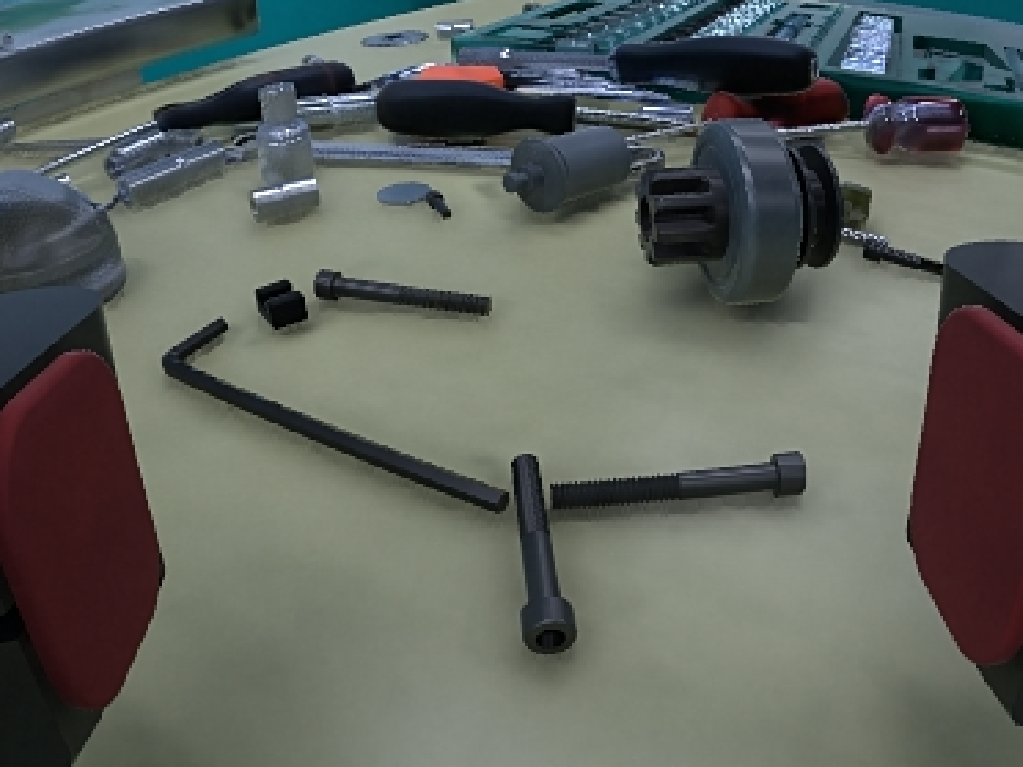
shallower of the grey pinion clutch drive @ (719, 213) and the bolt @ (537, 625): the bolt
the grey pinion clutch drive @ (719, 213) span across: 53 millimetres
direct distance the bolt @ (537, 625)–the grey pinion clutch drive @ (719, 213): 118 millimetres
